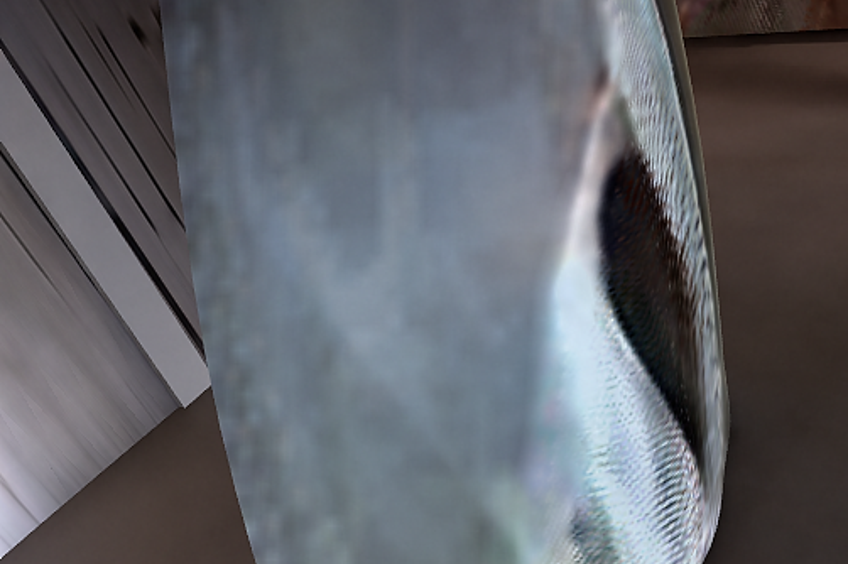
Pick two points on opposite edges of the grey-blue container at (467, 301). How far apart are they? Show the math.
True size ≈ 33.4 cm
Opposite edges: (202, 335), (716, 271)
Size in the image = √((716 − 202)² + (335 − 271)²) = 518 px
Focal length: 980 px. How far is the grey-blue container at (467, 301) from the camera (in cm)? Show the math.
Depth = focal length × true size / size in the image = 980 × 33.4 / 518 = 63.2 cm
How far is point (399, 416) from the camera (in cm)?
60.3
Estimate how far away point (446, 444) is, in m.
0.61
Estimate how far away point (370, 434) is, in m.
0.60
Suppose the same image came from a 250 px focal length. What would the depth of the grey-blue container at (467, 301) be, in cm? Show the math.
Depth = focal length × true size / size in the image = 250 × 33.4 / 518 = 16.1 cm
